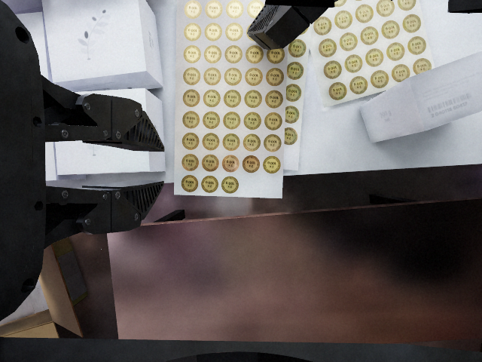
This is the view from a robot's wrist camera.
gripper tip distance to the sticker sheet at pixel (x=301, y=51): 8.7 inches
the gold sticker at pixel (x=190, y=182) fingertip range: 3.5 inches
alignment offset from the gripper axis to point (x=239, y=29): 3.0 inches to the right and 6.4 inches up
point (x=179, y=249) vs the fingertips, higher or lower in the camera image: lower
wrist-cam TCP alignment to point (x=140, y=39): 1.0 inches to the left and 5.2 inches up
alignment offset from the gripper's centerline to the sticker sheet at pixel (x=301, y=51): 5.9 inches to the right and 5.4 inches up
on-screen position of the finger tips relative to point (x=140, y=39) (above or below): below
